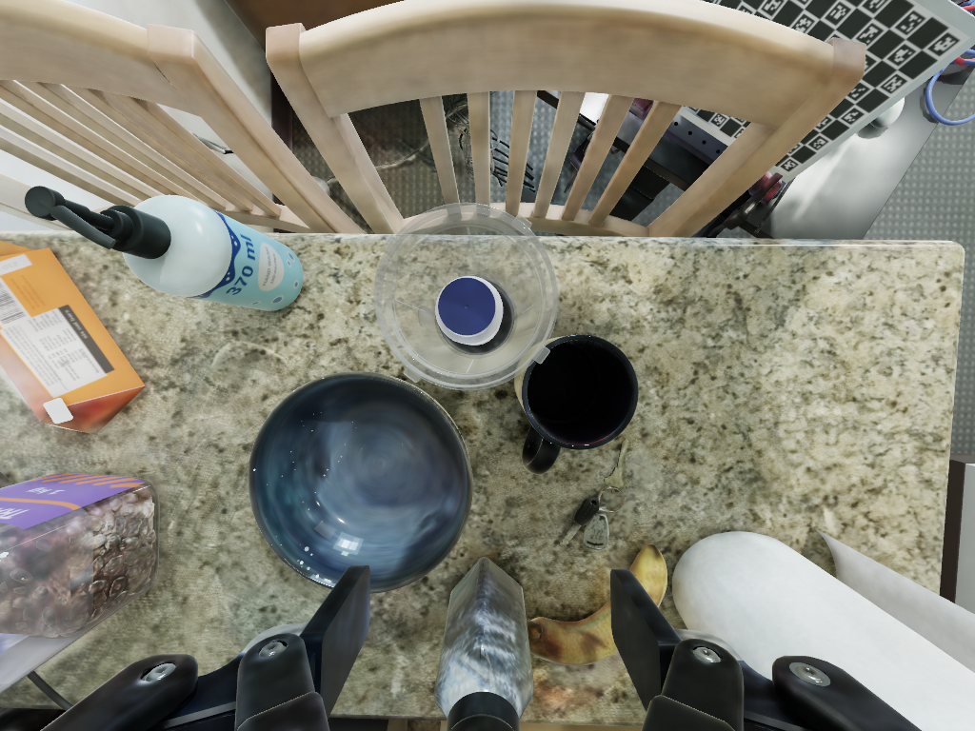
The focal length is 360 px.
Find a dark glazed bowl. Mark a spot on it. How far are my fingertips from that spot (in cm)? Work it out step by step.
Where the fingertips would meet: at (489, 581), depth ≈ 12.8 cm
Dark glazed bowl: at (336, 469), depth ≈ 35.1 cm
Forward = object depth - fingertip depth = 35.1 - 12.8 = 22.3 cm
Right of the fingertips ≈ -14.8 cm
Down from the fingertips ≈ 2.5 cm
Distance = √(forward² + right² + down²) = √(22.3² + (-14.8)² + 2.5²) = 26.9 cm
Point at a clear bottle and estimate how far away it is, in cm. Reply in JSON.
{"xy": [477, 651], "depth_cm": 25.0}
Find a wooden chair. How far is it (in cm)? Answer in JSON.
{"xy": [768, 79], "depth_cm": 28.7}
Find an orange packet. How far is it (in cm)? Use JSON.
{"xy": [81, 389], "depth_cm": 33.4}
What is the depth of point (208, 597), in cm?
37.0
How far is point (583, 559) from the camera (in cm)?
36.2
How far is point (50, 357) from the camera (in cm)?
33.0
